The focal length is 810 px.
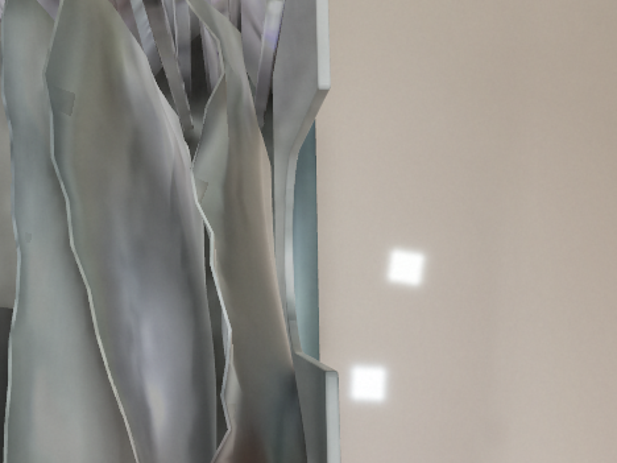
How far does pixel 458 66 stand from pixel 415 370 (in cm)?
8.8

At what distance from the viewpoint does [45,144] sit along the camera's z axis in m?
0.105

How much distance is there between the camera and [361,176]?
23.1cm

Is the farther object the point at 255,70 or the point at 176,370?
the point at 255,70

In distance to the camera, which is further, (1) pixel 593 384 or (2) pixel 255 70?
(1) pixel 593 384

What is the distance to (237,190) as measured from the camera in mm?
121

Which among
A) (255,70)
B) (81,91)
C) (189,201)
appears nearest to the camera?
(81,91)

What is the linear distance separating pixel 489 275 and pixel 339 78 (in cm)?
7.1

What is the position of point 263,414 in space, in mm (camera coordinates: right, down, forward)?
(-7, 27, 117)

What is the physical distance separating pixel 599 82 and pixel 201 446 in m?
0.175

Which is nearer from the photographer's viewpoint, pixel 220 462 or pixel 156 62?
pixel 220 462

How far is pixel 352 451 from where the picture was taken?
8.72 inches

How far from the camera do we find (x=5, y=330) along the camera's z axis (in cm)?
11.2

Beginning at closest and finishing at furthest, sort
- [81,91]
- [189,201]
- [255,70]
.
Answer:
[81,91]
[189,201]
[255,70]

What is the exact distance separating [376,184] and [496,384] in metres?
0.065

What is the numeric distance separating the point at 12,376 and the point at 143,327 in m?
0.021

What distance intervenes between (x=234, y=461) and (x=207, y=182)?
3.8 cm

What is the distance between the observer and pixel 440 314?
22.9 centimetres

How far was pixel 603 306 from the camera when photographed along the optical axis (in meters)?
0.234

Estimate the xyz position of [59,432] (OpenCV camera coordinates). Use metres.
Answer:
(-0.033, 0.027, 0.105)

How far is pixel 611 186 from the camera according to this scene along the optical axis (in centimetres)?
23.8

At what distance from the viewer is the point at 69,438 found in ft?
0.352

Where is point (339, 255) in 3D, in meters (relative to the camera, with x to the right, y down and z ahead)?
(0.009, 0.007, 0.228)
